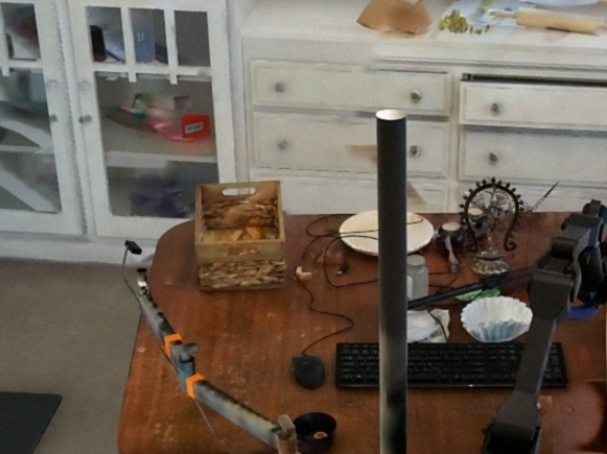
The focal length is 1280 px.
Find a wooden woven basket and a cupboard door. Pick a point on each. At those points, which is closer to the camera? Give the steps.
Wooden woven basket: at (212, 209), depth ≈ 300.3 cm
Cupboard door: at (203, 63), depth ≈ 408.3 cm
Depths: 300.3 < 408.3
Closer to the camera: wooden woven basket
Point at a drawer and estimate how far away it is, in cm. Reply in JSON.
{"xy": [277, 149], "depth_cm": 420.1}
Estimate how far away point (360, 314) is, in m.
2.727
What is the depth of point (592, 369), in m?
2.575
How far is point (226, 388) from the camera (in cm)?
247.2
